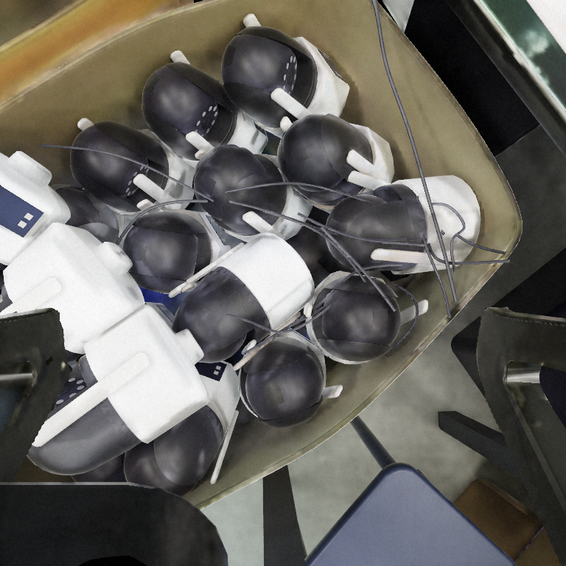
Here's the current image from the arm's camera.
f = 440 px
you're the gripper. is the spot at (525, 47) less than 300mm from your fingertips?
no

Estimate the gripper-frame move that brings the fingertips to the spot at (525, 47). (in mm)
You'd move 229mm right, 102mm up and 373mm forward.

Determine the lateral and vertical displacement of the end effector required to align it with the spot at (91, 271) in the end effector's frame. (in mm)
Move the gripper 204mm left and 114mm down.

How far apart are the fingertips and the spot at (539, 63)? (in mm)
448mm away.

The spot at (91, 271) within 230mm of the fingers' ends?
no

